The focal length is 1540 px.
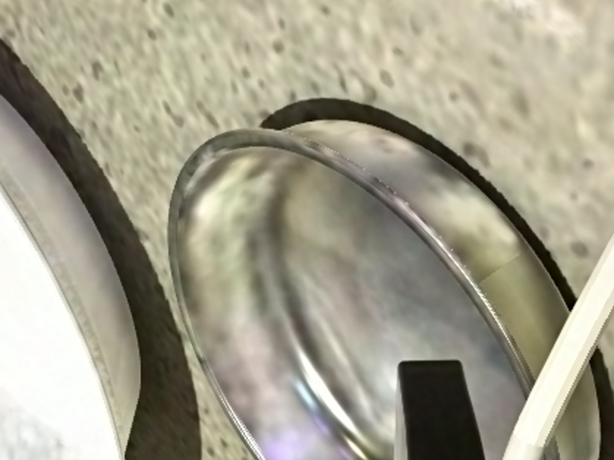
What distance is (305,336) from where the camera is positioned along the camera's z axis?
1.393 ft

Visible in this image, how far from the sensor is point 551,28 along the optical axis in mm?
301

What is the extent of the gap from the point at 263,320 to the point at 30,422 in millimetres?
205

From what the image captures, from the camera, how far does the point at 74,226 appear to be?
479 millimetres

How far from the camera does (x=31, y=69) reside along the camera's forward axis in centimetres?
47.7

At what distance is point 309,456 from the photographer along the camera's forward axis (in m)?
0.42

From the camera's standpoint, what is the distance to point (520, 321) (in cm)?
31.9

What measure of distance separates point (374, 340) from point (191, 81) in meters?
0.08

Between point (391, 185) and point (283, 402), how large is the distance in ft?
0.38

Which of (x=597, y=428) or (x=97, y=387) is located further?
(x=97, y=387)

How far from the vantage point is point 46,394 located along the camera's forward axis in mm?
585

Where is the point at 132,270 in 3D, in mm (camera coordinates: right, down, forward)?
(-55, 13, 491)

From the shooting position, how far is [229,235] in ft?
1.34

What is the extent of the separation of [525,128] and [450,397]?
6.80 inches

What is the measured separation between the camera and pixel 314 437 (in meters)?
0.42

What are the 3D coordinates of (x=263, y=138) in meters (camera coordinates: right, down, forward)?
(-0.010, -0.020, 0.344)

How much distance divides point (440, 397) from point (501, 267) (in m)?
0.17

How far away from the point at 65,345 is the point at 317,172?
195mm

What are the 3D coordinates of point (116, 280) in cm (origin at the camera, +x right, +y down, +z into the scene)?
(-6.1, 1.6, 49.5)
